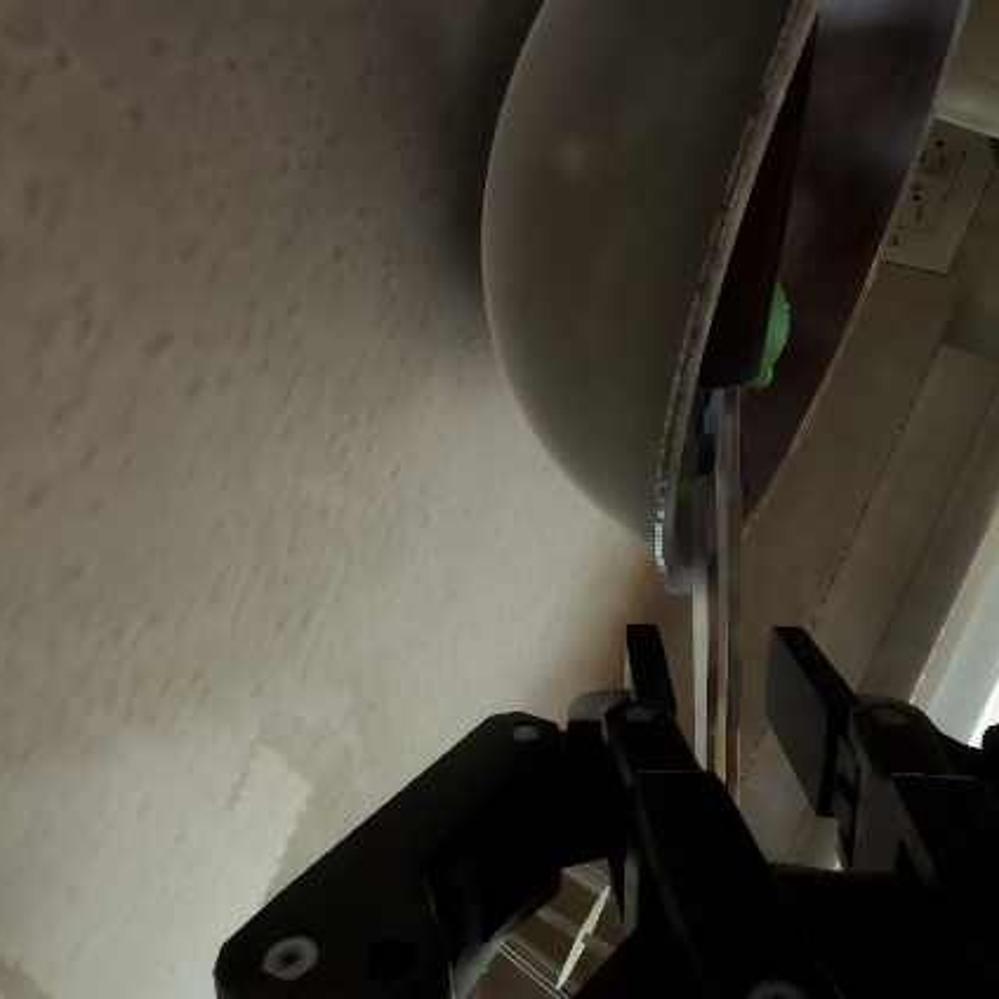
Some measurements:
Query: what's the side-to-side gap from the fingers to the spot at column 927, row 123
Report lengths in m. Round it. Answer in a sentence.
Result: The lateral shift required before the jaws line up with the spot at column 927, row 123 is 0.09 metres right.
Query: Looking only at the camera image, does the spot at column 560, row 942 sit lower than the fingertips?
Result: Yes.
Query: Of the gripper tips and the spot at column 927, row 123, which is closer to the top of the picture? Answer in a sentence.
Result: The spot at column 927, row 123 is closer to the top edge than the gripper tips.
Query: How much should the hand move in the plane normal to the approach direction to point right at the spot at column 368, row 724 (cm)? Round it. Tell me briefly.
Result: Go 10 centimetres left and 5 centimetres down.
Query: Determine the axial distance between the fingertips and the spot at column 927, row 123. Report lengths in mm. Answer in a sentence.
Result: For the fingertips to be even with the spot at column 927, row 123, the arm must advance 114 millimetres.
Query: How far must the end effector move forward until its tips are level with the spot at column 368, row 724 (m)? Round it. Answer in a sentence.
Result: Along the tool axis, the spot at column 368, row 724 sits beyond the tool tip by 0.06 metres.
